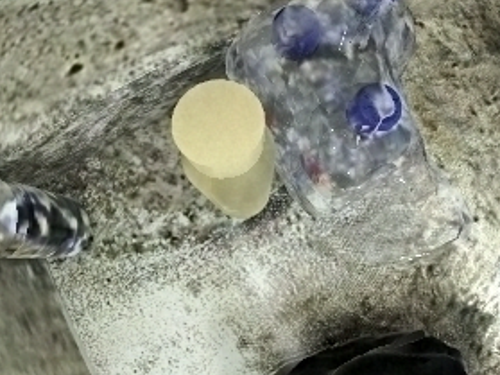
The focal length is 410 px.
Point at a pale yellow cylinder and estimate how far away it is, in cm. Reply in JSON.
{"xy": [219, 164], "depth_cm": 17.6}
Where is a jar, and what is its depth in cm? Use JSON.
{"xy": [61, 230], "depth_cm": 34.6}
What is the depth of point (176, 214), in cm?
40.4
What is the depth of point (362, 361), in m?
0.272
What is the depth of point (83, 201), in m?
0.408
